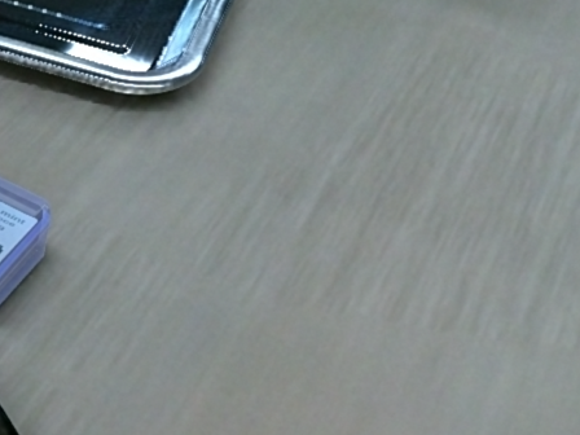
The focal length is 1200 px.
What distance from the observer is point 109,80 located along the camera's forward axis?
53.6 cm

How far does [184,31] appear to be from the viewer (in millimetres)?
584

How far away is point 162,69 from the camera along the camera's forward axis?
21.60 inches

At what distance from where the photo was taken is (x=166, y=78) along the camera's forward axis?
544 mm

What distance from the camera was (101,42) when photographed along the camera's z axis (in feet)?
1.896

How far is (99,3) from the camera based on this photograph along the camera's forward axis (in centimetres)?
60.1

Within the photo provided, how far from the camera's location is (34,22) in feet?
1.899

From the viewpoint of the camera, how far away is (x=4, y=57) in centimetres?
53.8
